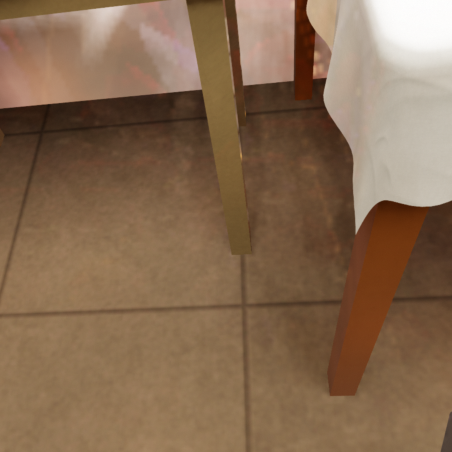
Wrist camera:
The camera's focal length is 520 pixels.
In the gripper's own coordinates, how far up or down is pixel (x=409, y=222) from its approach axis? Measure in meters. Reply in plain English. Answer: The up/down offset of pixel (x=409, y=222) from the tool axis, in the gripper's own frame, is 0.082 meters down.
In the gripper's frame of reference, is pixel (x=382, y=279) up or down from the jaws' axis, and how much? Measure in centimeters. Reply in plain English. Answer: The up/down move of the end effector in its own frame that lines it up with pixel (x=382, y=279) is 16.7 centimeters down.
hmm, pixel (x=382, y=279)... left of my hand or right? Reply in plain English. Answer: With respect to the fingers, pixel (x=382, y=279) is located on the right.
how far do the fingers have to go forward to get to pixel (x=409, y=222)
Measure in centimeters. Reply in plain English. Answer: Along the gripper's pointing direction, pixel (x=409, y=222) lies ahead of the fingertips by 30.8 centimeters.
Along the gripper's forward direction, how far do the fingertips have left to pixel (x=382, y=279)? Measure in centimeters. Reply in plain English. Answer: Projected onto the approach axis, the distance from the fingertips to pixel (x=382, y=279) comes to 36.5 centimeters.
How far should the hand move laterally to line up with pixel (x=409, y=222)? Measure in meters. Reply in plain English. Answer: The left-right offset of pixel (x=409, y=222) with respect to the end effector is 0.170 meters to the right.
